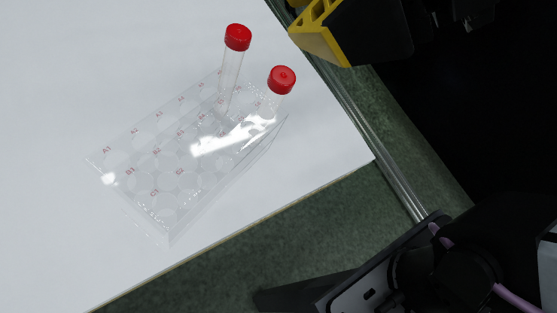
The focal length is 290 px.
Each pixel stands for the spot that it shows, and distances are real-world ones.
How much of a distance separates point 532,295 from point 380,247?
896mm

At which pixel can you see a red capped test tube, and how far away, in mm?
[228,69], 252 mm

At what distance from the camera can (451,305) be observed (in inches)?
8.67

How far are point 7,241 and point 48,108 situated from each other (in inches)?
4.96

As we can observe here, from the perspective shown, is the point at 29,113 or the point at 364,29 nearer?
the point at 364,29

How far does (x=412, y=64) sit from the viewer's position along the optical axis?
3.736 ft

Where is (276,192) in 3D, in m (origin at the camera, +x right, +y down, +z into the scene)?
(-0.002, 0.039, 0.315)

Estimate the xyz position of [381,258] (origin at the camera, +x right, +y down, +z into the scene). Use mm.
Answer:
(110, 109, 311)

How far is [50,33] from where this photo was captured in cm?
31.8

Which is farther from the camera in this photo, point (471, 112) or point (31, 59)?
point (471, 112)

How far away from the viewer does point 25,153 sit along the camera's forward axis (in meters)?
0.257

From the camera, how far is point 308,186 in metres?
0.331

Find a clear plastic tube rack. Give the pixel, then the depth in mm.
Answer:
[173,181], 213 mm

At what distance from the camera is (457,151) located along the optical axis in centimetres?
111.1

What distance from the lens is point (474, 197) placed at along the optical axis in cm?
111.5

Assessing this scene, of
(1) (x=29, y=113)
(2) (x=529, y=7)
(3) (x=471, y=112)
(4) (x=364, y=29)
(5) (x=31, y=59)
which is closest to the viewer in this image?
(4) (x=364, y=29)

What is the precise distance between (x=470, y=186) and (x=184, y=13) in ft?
3.812

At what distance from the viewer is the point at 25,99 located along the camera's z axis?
27.8cm

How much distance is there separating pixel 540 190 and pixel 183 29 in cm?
110.8
